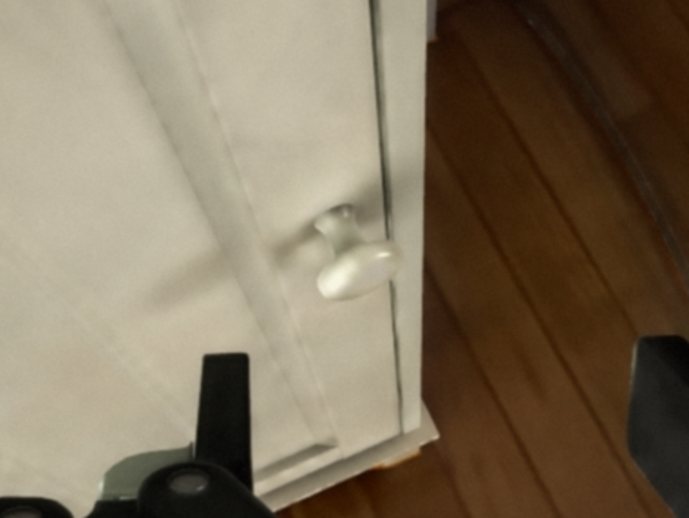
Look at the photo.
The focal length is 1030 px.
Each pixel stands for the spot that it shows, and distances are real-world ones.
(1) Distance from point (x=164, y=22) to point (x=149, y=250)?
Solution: They're about 10.9 centimetres apart.
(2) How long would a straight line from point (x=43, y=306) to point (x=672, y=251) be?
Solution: That's roughly 57.8 centimetres.
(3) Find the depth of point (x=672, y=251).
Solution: Approximately 77.6 centimetres.
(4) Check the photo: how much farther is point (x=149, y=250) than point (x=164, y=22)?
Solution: It's 9.7 centimetres deeper.
